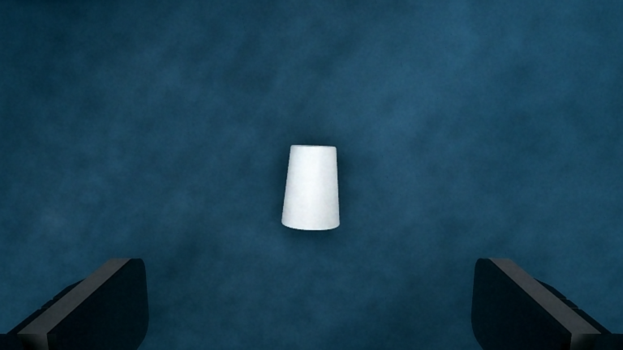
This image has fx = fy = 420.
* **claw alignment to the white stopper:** 0.3 cm right, then 2.0 cm up
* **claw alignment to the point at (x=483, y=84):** 6.1 cm right, then 5.5 cm up
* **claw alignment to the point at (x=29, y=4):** 9.4 cm left, then 8.1 cm up
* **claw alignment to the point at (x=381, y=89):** 2.5 cm right, then 5.3 cm up
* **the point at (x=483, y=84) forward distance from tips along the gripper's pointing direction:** 4.3 cm
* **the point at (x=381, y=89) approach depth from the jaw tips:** 4.2 cm
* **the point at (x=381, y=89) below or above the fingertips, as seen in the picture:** above
